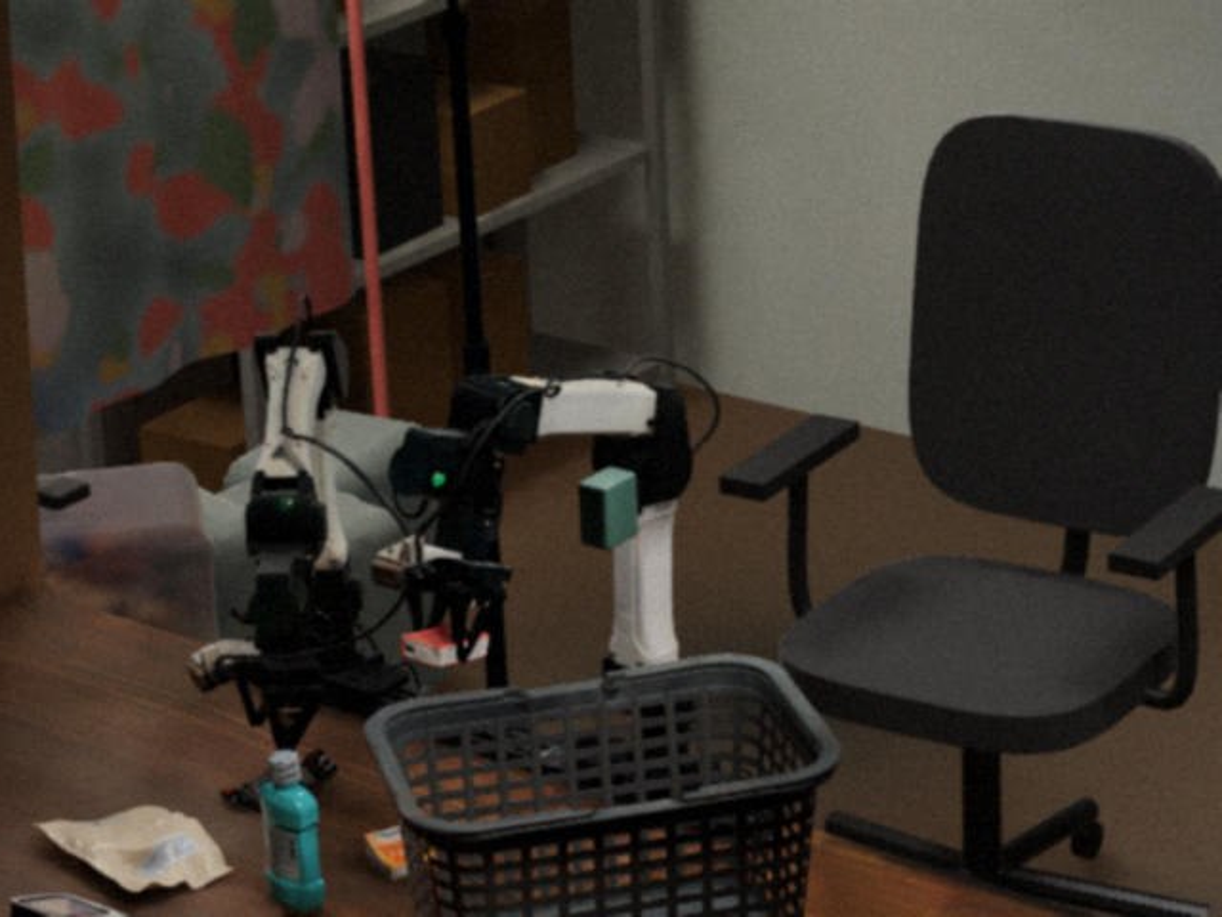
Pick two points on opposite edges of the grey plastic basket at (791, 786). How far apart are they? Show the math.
True size ~ 42.0 cm
Edges: (385, 785), (820, 785)
Size in the image = 820 - 385 = 435 px
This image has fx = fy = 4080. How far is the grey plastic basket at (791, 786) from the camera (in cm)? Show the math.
Distance from the camera = focal length * true size / size in the image = 4080 * 42.0 / 435 = 393.9 cm
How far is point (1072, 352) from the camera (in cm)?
556.3
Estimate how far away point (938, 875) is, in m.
4.320
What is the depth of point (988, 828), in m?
5.597
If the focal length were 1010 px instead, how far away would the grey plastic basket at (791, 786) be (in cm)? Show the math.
Distance from the camera = focal length * true size / size in the image = 1010 * 42.0 / 435 = 97.5 cm
